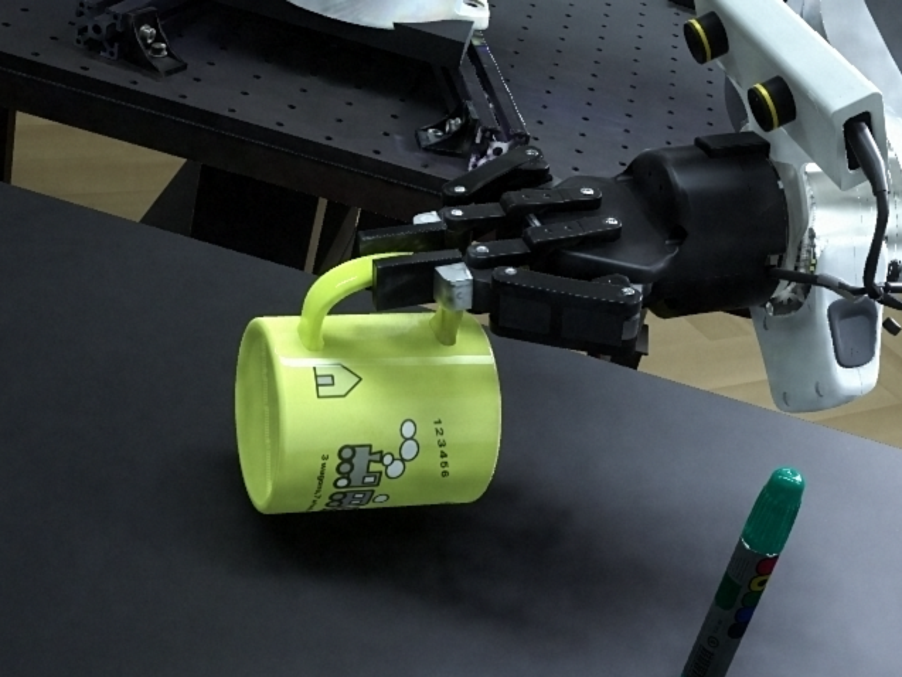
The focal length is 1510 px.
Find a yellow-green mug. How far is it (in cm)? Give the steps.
Location: (333, 412)
Edges: (359, 258), (373, 506)
Span in the image = sqrt((373 - 359)**2 + (506 - 258)**2) = 248 px
Actual span ~ 10.8 cm
Distance = focal length * actual span / span in the image = 1510 * 10.8 / 248 = 65.8 cm
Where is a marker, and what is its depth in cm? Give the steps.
Location: (711, 666)
Edges: (708, 612), (746, 629)
Span in the image = sqrt((746 - 708)**2 + (629 - 612)**2) = 42 px
Actual span ~ 1.7 cm
Distance = focal length * actual span / span in the image = 1510 * 1.7 / 42 = 61.1 cm
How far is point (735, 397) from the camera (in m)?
2.398
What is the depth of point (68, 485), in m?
0.651
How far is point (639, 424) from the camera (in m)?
0.813
